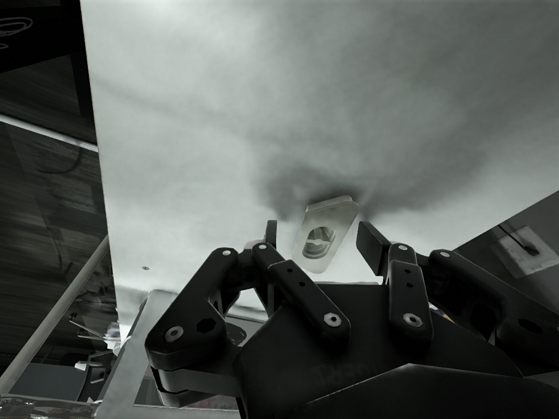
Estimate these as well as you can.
[request] Which sits closer to the camera, the point at (x=58, y=85) or the point at (x=67, y=297), in this frame?
[reply] It's the point at (x=67, y=297).
[request] What is the distance between the camera and the point at (x=513, y=60)? (in m)
[reply] Maybe 0.103 m.
[request] Can you tell how far the point at (x=145, y=42) is from the camera? (in m)
[reply] That's 0.101 m.
